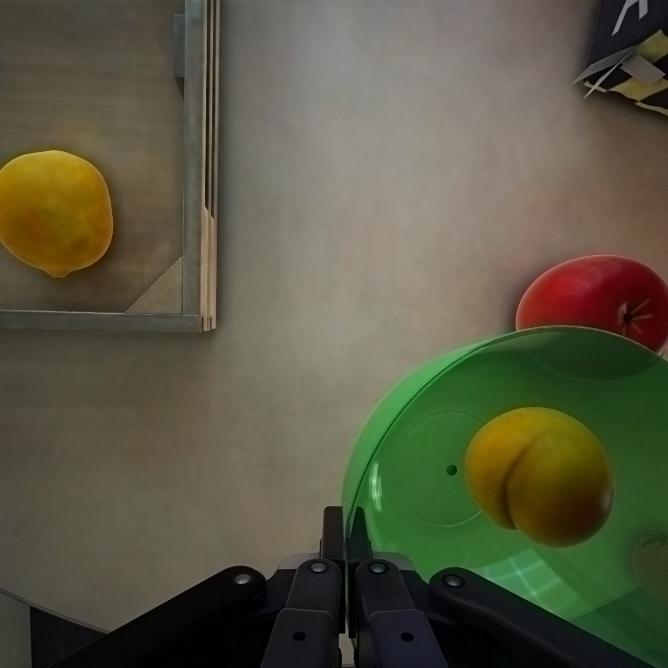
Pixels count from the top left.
the yellow lemon offset from fingertips	13.2 cm to the left, then 13.1 cm up, then 5.1 cm forward.
the fruit near <546, 491> relative offset (hand frame)	8.1 cm to the right, then 1.0 cm up, then 1.5 cm forward.
